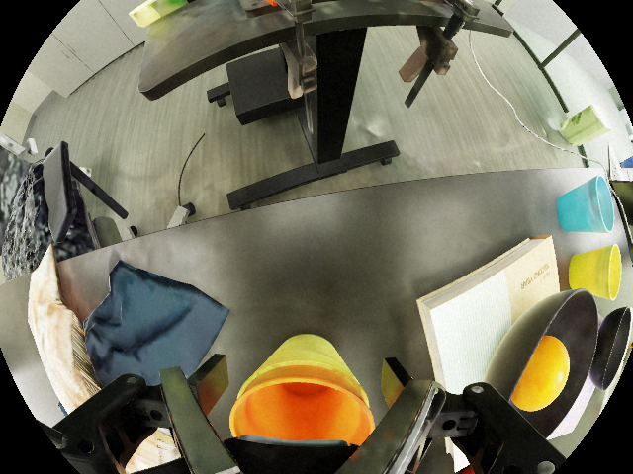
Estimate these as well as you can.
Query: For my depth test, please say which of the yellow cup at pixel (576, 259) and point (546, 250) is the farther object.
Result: the yellow cup at pixel (576, 259)
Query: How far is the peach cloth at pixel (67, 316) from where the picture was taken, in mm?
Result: approximately 163 mm
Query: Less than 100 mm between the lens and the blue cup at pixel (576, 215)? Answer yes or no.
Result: no
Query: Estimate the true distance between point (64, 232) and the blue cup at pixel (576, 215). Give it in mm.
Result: approximately 852 mm
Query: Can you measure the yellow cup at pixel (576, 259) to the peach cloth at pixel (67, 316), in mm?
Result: approximately 726 mm
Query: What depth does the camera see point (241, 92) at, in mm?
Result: approximately 798 mm
